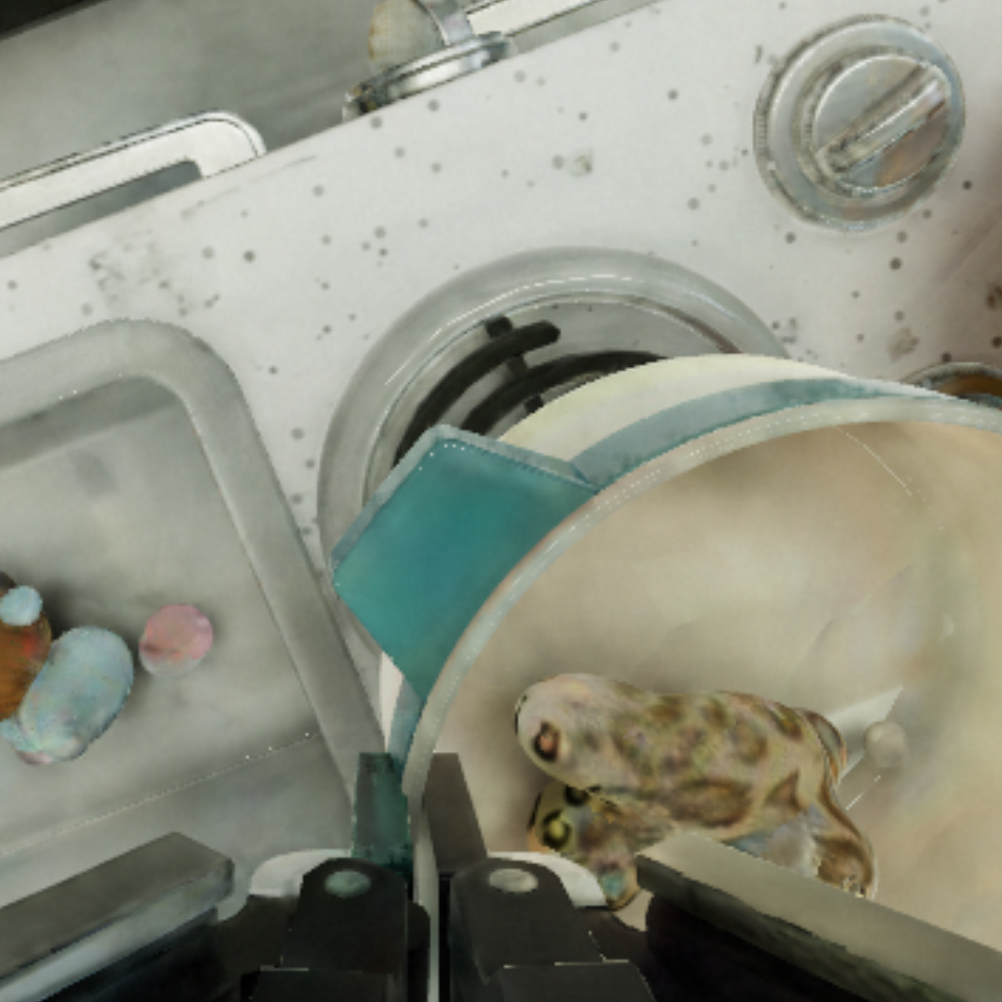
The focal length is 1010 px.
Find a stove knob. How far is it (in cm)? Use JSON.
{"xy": [873, 111], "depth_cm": 24.3}
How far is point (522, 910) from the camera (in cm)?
9.8
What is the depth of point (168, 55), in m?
0.786
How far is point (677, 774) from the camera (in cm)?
17.3
